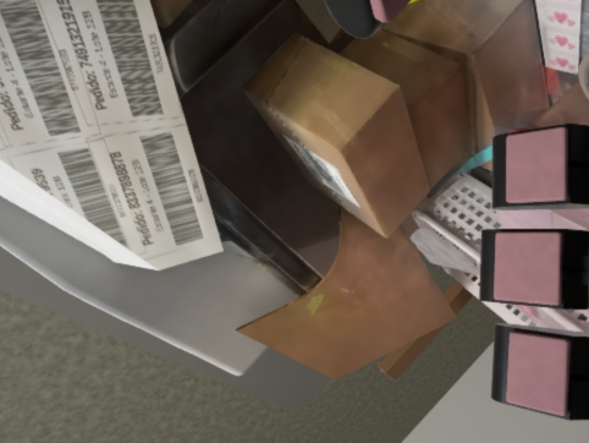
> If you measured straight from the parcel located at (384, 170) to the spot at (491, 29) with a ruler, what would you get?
about 13.8 centimetres
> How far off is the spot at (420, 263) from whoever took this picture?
about 62.1 centimetres
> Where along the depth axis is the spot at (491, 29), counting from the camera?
about 36.3 centimetres
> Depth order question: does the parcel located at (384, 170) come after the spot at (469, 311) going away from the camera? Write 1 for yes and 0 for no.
0
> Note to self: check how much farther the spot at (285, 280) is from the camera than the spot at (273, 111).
about 11.9 centimetres
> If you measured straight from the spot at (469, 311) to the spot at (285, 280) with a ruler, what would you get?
about 116.1 centimetres
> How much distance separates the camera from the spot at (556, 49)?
about 38.9 centimetres
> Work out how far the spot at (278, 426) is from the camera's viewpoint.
about 117.7 centimetres
